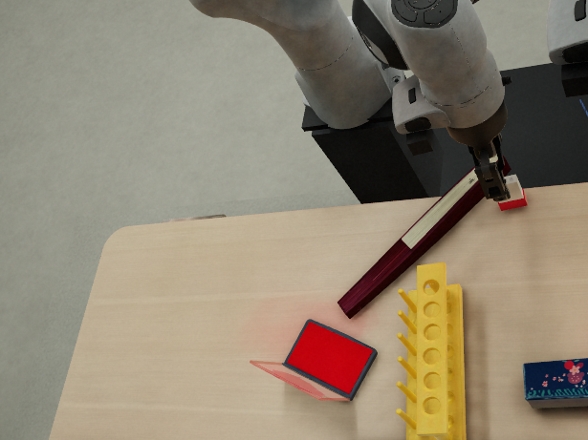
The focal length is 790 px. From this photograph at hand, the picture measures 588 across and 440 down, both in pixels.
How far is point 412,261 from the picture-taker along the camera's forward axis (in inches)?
45.54

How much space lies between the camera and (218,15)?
3.700ft

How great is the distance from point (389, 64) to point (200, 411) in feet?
1.99

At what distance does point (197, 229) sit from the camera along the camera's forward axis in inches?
54.13

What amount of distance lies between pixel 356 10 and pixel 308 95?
44.1 centimetres

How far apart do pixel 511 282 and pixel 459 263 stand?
80 mm

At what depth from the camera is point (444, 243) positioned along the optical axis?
1.16m

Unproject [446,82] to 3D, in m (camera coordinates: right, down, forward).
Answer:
(0.164, -0.148, 0.851)

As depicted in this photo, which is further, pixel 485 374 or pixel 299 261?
pixel 299 261

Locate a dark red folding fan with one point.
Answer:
(398,252)

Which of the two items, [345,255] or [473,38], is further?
[345,255]

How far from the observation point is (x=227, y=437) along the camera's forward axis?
3.788ft

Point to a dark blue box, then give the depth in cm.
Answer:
(562, 381), 95.2 cm

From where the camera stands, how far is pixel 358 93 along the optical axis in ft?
4.21

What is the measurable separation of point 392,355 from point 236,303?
28.3cm

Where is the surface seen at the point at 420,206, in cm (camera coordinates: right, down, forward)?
(19.2, -2.0, 120.3)

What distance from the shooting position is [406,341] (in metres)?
1.03

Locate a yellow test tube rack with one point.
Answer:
[439, 343]

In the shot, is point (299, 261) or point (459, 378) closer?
point (459, 378)

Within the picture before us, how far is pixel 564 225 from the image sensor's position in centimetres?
108.9
